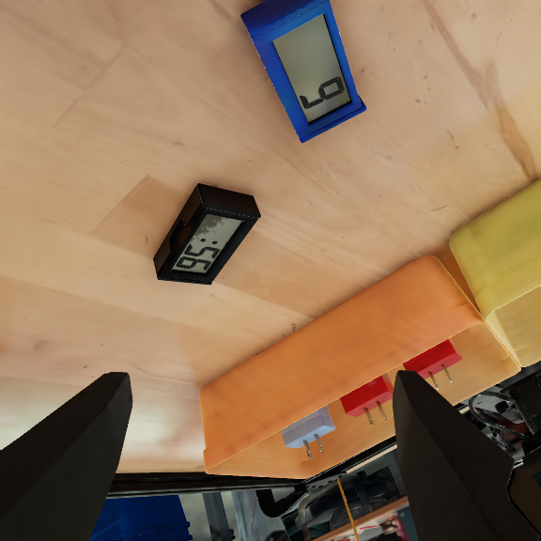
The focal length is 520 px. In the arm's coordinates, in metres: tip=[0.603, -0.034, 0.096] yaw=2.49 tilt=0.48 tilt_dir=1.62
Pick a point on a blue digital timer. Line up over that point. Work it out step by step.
Blue digital timer: at (303, 52)
Spot straight below the gripper: (152, 35)
Offset right in the picture: about 0.055 m
Offset up in the picture: about -0.011 m
Picture right, in the arm's axes = (cos(yaw), sin(yaw)) = (cos(2.49), sin(2.49)) = (-0.795, 0.606)
Picture up, in the arm's axes = (-sin(yaw), cos(yaw)) = (-0.606, -0.795)
Move = offset right * picture right + offset up * picture up = 0.055 * (-0.795, 0.606) + (-0.011) * (-0.606, -0.795) = (-0.037, 0.042) m
Target = tip + move = (0.603, -0.034) + (-0.037, 0.042) = (0.566, 0.008) m
Length of the move = sqrt((-0.037)^2 + 0.042^2) = 0.056 m
Lined up to begin with (within 0.02 m)? 0.056 >= 0.02, so no
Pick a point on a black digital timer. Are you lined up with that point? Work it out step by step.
Black digital timer: at (202, 258)
Spot straight below the gripper: (152, 35)
Offset right in the picture: about -0.003 m
Offset up in the picture: about -0.123 m
Picture right, in the arm's axes = (cos(yaw), sin(yaw)) = (cos(2.49), sin(2.49)) = (-0.795, 0.606)
Picture up, in the arm's axes = (-sin(yaw), cos(yaw)) = (-0.606, -0.795)
Move = offset right * picture right + offset up * picture up = -0.003 * (-0.795, 0.606) + (-0.123) * (-0.606, -0.795) = (0.077, 0.096) m
Target = tip + move = (0.603, -0.034) + (0.077, 0.096) = (0.680, 0.062) m
Length of the move = sqrt(0.077^2 + 0.096^2) = 0.123 m
Lined up (within 0.02 m)? 0.123 >= 0.02, so no
